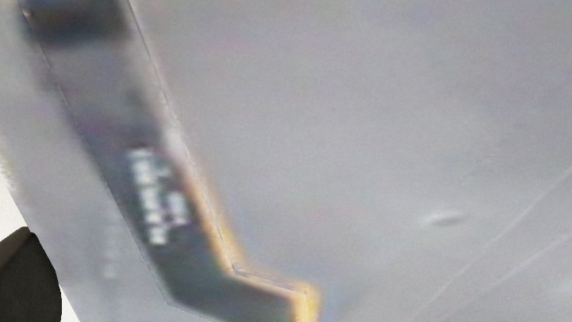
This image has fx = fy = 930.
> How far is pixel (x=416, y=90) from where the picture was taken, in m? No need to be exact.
0.09
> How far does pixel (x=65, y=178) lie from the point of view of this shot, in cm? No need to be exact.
10
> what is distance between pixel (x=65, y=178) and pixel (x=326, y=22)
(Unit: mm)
38
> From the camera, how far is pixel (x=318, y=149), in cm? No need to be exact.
10
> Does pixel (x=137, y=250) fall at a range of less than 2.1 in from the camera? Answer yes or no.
no
